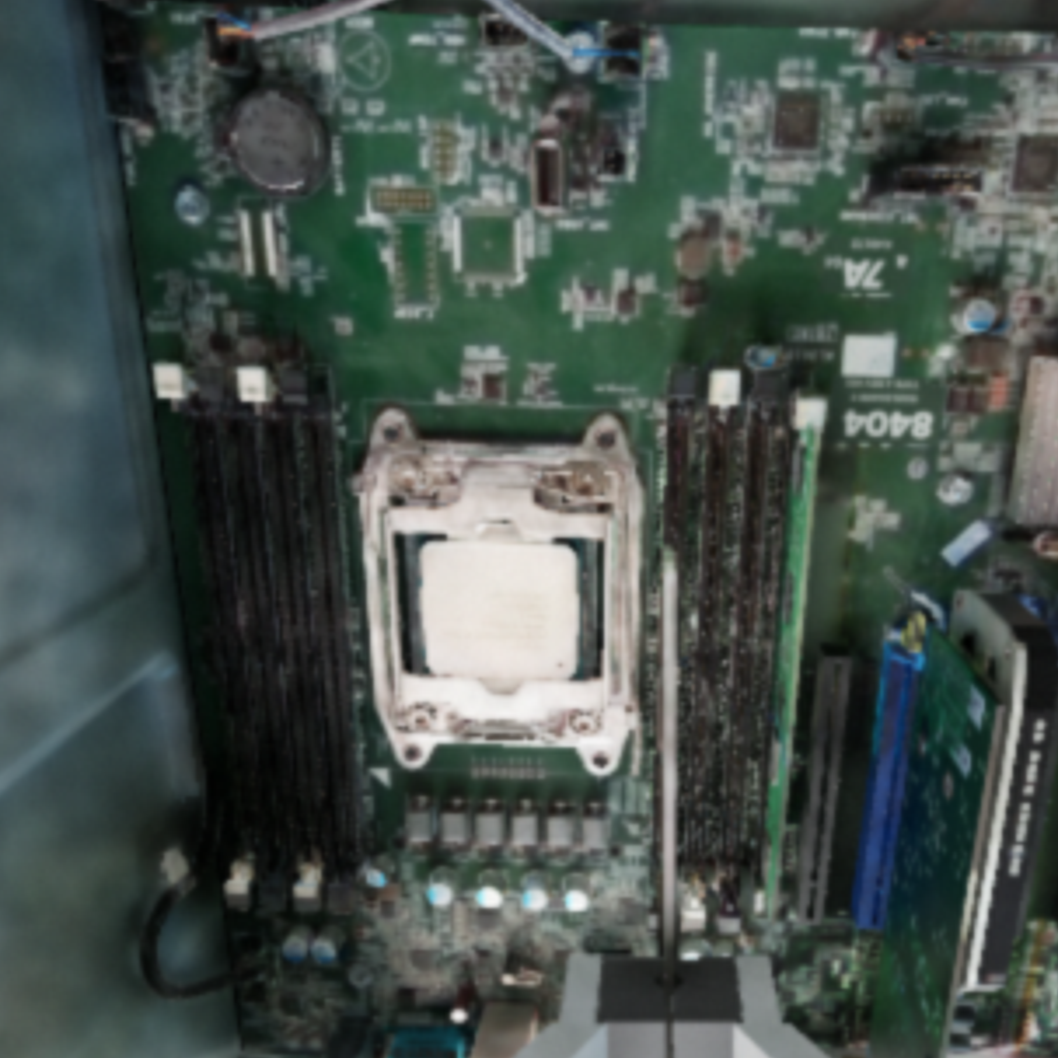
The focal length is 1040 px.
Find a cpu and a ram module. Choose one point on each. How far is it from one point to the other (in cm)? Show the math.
Cpu: pixel (535, 616), depth ≈ 28.3 cm
Ram module: pixel (672, 640), depth ≈ 13.8 cm
Offset in the image plane ≈ 3.5 cm
Depth offset = 28.3 - 13.8 = 14.5 cm
Straight-line distance = sqrt(offset in the image plane^2 + depth offset^2) = sqrt(3.5^2 + 14.5^2) = 14.9 cm
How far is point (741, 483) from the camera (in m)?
0.277
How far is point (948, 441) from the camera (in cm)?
27.2
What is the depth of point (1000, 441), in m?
0.272
